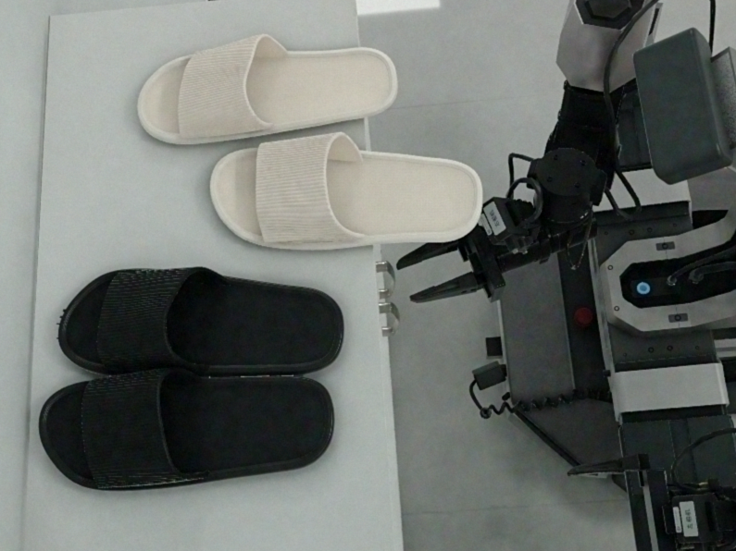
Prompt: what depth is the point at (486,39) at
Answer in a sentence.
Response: It's roughly 1949 mm from the lens.

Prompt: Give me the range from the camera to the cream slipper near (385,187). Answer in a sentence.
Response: It's 876 mm away.

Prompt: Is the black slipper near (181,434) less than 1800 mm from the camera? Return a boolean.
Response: true

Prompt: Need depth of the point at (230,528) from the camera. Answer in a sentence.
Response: It's 796 mm away.

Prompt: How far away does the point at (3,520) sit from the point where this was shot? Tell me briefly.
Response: About 760 mm.

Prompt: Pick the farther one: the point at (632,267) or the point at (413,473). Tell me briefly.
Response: The point at (413,473).

